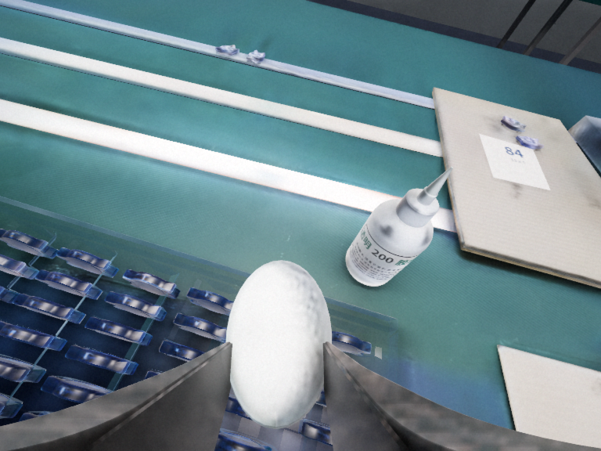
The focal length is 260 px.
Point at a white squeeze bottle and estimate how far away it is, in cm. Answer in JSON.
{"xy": [389, 233], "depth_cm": 20.5}
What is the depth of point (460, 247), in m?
0.324
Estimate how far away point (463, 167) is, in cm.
40.3
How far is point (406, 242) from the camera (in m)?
0.202
